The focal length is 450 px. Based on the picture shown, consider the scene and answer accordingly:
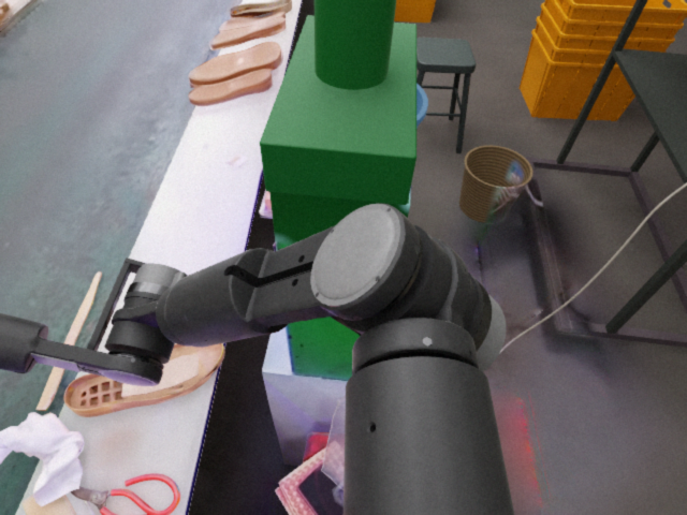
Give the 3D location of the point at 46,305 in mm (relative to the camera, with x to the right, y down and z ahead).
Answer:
(-626, 101, 943)

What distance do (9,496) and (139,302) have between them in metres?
0.455

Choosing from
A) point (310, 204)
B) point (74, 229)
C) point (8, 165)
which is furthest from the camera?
point (8, 165)

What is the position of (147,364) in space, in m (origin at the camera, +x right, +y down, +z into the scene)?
(-0.235, 0.128, 0.536)

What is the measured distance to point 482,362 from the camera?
382 millimetres

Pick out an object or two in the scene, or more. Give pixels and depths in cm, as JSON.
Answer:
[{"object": "pink bumpy rectangle", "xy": [292, 484], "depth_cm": 94.0}, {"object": "red-handled scissors", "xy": [99, 501], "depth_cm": 66.1}, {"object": "brown sole", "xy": [209, 69], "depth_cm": 141.9}, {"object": "white cloth", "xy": [43, 442], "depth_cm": 67.9}, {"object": "wooden stick", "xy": [71, 340], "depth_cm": 88.6}]

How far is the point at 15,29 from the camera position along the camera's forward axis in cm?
173.0

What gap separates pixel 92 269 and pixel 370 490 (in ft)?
3.146

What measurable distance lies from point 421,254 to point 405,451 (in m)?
0.134

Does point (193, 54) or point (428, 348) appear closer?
point (428, 348)

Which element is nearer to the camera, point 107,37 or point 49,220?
point 49,220

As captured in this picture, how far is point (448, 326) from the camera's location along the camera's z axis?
31.0 cm

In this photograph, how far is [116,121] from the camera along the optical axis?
1.369 meters

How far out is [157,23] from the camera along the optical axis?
1.810m

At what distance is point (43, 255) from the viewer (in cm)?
102.7

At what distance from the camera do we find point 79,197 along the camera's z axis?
115.2cm

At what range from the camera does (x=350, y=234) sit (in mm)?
341

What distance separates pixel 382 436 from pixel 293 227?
1.192ft
